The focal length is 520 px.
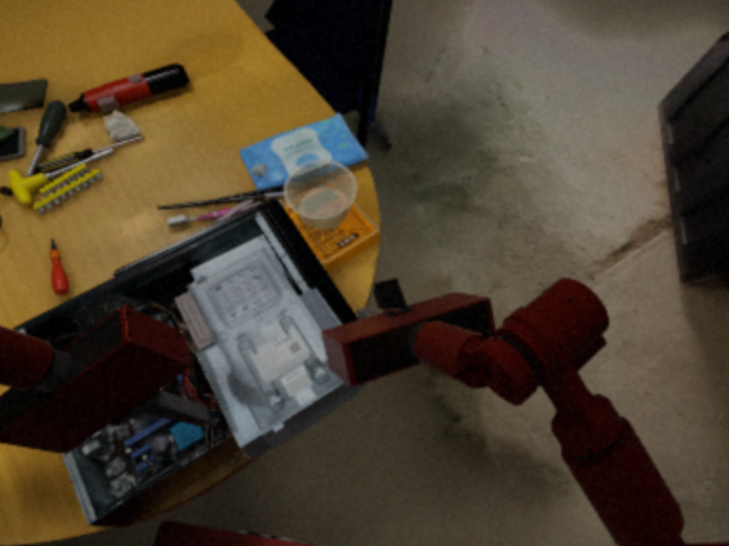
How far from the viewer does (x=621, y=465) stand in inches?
14.52

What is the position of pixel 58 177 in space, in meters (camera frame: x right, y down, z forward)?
(-0.515, -0.161, 0.930)

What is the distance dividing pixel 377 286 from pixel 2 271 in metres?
0.647

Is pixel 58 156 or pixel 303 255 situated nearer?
pixel 303 255

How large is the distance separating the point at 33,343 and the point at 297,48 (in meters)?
1.195

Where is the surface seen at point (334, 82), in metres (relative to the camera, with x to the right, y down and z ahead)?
(-0.078, -0.502, 1.384)

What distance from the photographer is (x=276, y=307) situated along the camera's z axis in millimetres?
689

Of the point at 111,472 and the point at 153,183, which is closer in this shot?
the point at 111,472

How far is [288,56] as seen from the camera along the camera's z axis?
56.35 inches

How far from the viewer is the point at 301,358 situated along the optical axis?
634 mm

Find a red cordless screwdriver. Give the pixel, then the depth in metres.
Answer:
(147, 90), 0.986 metres

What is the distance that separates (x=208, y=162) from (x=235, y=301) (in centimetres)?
35.0

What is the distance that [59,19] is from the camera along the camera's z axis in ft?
3.675

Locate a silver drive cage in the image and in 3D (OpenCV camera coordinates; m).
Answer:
(261, 322), at (-0.129, 0.063, 0.677)

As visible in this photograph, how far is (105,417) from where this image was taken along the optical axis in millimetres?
529

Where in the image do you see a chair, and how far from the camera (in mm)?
(366, 111), 1357 mm

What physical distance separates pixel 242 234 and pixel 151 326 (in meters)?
0.331

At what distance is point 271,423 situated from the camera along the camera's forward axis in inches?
23.19

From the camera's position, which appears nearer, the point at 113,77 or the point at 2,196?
the point at 2,196

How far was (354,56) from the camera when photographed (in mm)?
1389

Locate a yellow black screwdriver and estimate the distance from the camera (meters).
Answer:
[44,168], 0.929 meters
